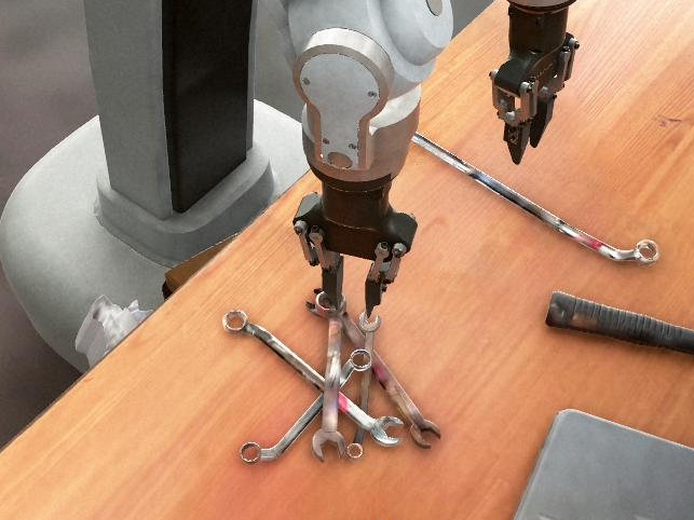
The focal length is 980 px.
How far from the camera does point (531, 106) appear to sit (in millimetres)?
877

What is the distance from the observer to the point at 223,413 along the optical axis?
2.714 feet

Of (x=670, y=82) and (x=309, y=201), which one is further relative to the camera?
(x=670, y=82)

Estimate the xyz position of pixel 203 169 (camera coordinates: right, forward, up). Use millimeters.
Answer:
(-212, 1452, 133)

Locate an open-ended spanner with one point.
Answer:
[416, 424]

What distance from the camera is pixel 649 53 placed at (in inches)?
44.06

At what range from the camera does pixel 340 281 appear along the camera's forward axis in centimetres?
81.0

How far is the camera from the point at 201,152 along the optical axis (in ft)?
4.644

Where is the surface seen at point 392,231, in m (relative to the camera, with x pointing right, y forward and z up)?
(0.034, 0.725, 0.021)

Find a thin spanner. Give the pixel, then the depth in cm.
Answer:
(364, 391), 83.0 cm

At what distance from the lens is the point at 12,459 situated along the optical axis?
0.800 m

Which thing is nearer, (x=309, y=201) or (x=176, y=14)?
(x=309, y=201)

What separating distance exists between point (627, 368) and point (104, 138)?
859 millimetres

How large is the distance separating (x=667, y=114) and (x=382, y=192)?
1.647 ft

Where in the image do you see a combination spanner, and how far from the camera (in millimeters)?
[332, 393], 822 millimeters

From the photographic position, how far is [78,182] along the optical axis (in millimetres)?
1621

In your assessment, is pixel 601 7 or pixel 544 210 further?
pixel 601 7

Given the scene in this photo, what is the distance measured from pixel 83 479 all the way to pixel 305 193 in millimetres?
356

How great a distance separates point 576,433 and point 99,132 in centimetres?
116.4

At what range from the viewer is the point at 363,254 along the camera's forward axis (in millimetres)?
753

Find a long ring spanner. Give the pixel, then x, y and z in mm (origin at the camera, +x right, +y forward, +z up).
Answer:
(621, 257), at (260, 924, 3)
